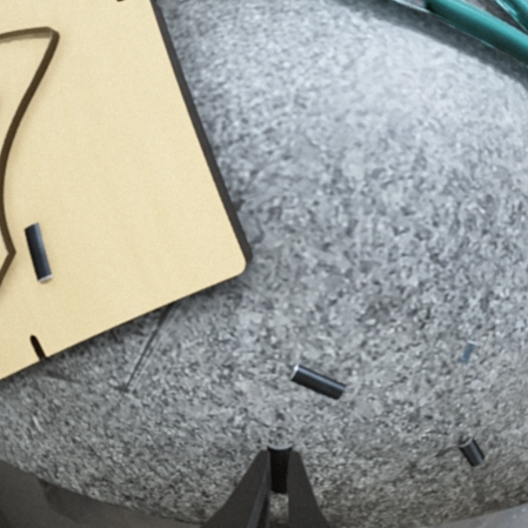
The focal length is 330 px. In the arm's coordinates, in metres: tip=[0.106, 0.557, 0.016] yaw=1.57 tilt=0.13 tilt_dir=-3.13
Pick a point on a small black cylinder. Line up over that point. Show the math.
Small black cylinder: at (315, 382)
Going straight down, the gripper lands at: (285, 399)
Gap right in the picture ≈ 0.013 m
Gap up in the picture ≈ 0.011 m
Picture right, in the arm's axes = (cos(yaw), sin(yaw)) = (cos(1.57), sin(1.57)) = (0.001, 1.000)
Picture up, in the arm's axes = (-sin(yaw), cos(yaw)) = (-1.000, 0.001)
Move = gap right × picture right + gap up × picture up = 0.013 × (0.001, 1.000) + 0.011 × (-1.000, 0.001) = (-0.011, 0.013) m
Target = tip + move = (0.106, 0.557) + (-0.011, 0.013) = (0.095, 0.570) m
Length of the move = √((-0.011)² + 0.013²) = 0.017 m
Already lined up (within 0.02 m)? 0.017 < 0.02, so yes
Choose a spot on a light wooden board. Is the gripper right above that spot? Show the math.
Light wooden board: at (60, 140)
Going straight down, the gripper lands at: (285, 399)
Gap right in the picture ≈ -0.089 m
Gap up in the picture ≈ 0.118 m
Picture right, in the arm's axes = (cos(yaw), sin(yaw)) = (cos(1.57), sin(1.57)) = (0.001, 1.000)
Picture up, in the arm's axes = (-sin(yaw), cos(yaw)) = (-1.000, 0.001)
Move = gap right × picture right + gap up × picture up = -0.089 × (0.001, 1.000) + 0.118 × (-1.000, 0.001) = (-0.118, -0.089) m
Target = tip + move = (0.106, 0.557) + (-0.118, -0.089) = (-0.012, 0.468) m
Length of the move = √((-0.118)² + (-0.089)²) = 0.148 m
Lined up (within 0.02 m)? 0.148 ≥ 0.02, so no
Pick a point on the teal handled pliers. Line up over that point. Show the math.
Teal handled pliers: at (512, 42)
Going straight down, the gripper lands at: (285, 399)
Gap right in the picture ≈ 0.095 m
Gap up in the picture ≈ 0.162 m
Picture right, in the arm's axes = (cos(yaw), sin(yaw)) = (cos(1.57), sin(1.57)) = (0.001, 1.000)
Picture up, in the arm's axes = (-sin(yaw), cos(yaw)) = (-1.000, 0.001)
Move = gap right × picture right + gap up × picture up = 0.095 × (0.001, 1.000) + 0.162 × (-1.000, 0.001) = (-0.162, 0.095) m
Target = tip + move = (0.106, 0.557) + (-0.162, 0.095) = (-0.056, 0.652) m
Length of the move = √((-0.162)² + 0.095²) = 0.188 m
Already lined up (within 0.02 m)? 0.188 ≥ 0.02, so no
